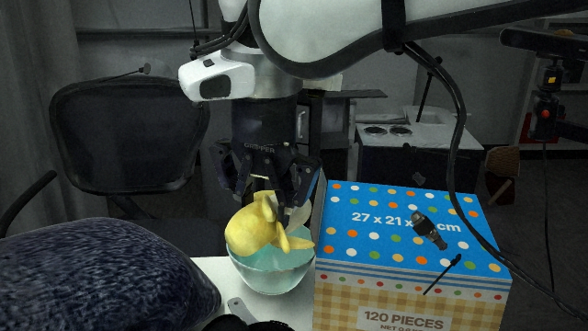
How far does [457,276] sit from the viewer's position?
65.4 cm

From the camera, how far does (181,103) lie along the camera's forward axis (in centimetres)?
155.2

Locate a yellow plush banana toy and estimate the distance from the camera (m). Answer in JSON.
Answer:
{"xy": [265, 228], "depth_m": 0.559}

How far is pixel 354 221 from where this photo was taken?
766mm

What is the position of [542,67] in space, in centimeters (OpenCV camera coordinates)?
(39.5, -15.5, 73.4)

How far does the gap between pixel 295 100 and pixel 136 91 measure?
116.5 centimetres

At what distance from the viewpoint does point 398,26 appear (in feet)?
1.03

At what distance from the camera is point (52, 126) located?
1447 millimetres

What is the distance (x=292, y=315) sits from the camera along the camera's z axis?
795 mm

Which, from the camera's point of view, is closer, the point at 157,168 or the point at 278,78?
the point at 278,78

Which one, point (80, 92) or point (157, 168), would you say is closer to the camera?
point (80, 92)

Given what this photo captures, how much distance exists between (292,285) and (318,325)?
0.10m

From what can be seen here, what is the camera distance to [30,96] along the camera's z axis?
1.63 metres

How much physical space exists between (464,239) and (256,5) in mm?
543

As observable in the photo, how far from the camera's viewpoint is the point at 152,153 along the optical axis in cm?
158.0

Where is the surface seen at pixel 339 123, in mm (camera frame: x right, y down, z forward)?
(248, -228, 2521)

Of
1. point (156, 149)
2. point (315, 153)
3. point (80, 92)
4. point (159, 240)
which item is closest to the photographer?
point (159, 240)

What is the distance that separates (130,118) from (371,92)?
1341 mm
